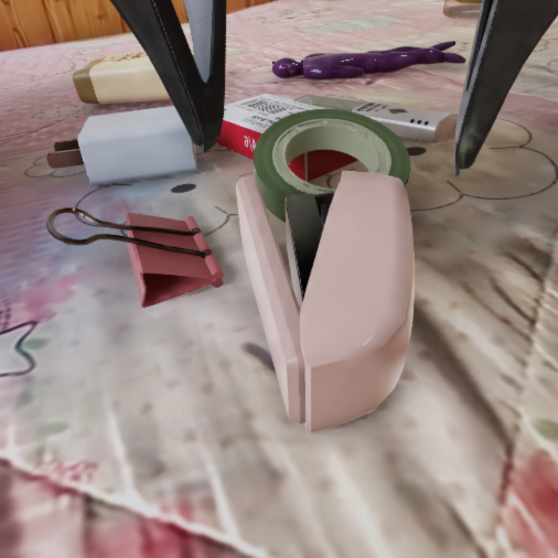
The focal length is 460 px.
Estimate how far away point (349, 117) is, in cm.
15.3
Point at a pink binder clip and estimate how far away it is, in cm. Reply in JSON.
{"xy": [180, 249], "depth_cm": 12.1}
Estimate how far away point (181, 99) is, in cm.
13.8
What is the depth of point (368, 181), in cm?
10.4
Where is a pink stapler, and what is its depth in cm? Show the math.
Position in the image: (365, 248)
Edges: (258, 307), (414, 290)
Size in the image = √((414 - 258)² + (307 - 290)²) = 157 px
Real size ≈ 3.1 cm
Depth = focal length × real size / size in the image = 460 × 3.1 / 157 = 9.1 cm
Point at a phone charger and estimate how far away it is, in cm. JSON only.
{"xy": [109, 156], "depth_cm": 17.3}
